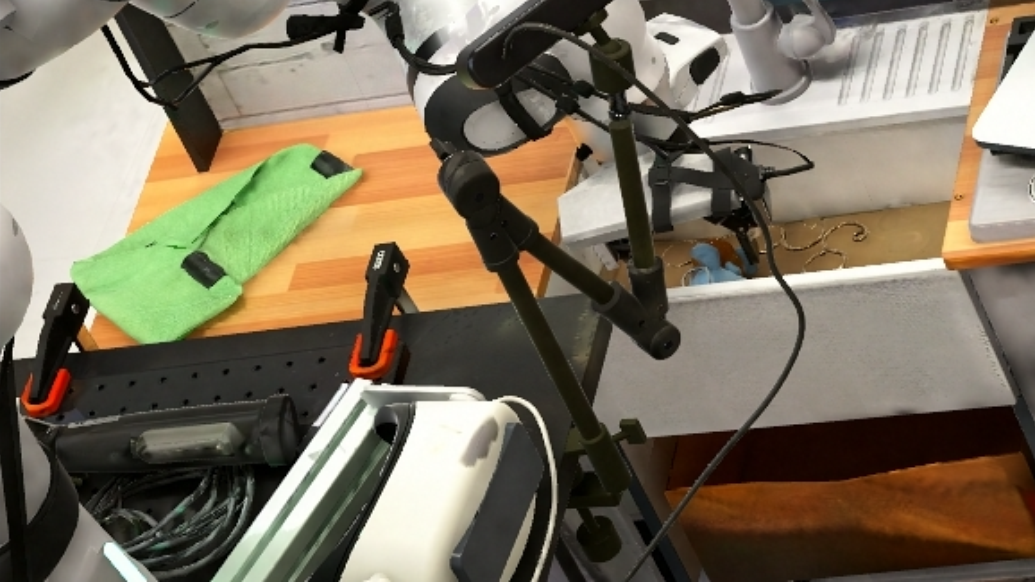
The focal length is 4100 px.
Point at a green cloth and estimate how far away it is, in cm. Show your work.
Pixel: (221, 231)
Edge pixels: (102, 314), (363, 171)
Span in the image = sqrt((363 - 102)^2 + (314 - 171)^2) = 298 px
Physical span ≈ 23.7 cm
Depth = focal length * physical span / span in the image = 4100 * 23.7 / 298 = 326.1 cm
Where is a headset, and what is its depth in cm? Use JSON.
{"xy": [428, 502], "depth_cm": 261.5}
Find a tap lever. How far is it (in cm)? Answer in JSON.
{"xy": [803, 38], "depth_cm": 311.9}
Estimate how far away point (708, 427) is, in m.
3.172
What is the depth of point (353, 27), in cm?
299.9
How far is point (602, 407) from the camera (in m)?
3.182
